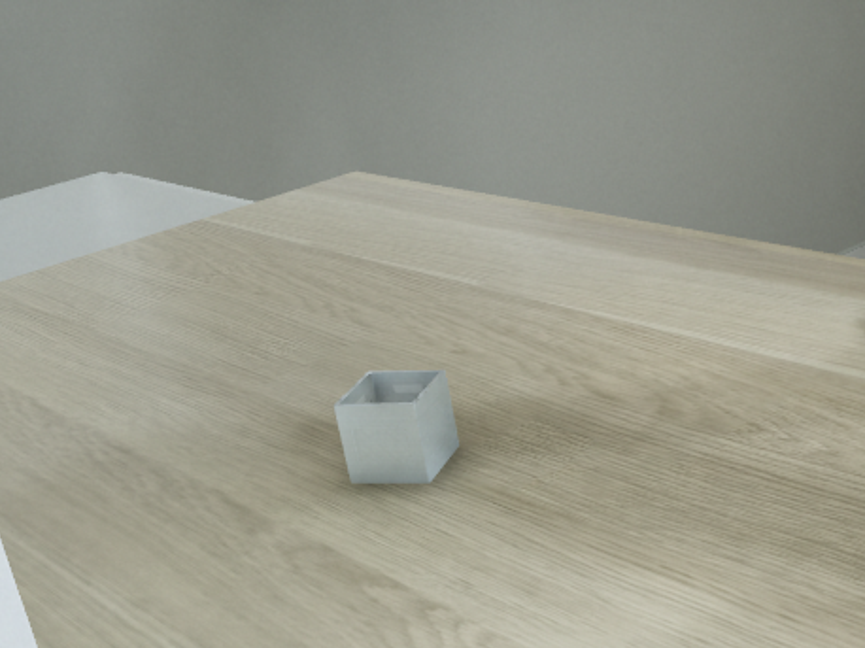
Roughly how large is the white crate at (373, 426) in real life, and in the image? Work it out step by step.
True size ≈ 5.4 cm
Opposite edges: (338, 426), (454, 426)
Apparent size = 454 - 338 = 116 px
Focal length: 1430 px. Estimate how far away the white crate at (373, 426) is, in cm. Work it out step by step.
Distance from the camera = focal length * true size / apparent size = 1430 * 5.4 / 116 = 66.6 cm
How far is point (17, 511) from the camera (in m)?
0.66
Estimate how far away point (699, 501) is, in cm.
58.9
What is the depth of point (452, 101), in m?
2.21
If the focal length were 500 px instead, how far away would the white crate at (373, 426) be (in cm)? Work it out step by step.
Distance from the camera = focal length * true size / apparent size = 500 * 5.4 / 116 = 23.3 cm
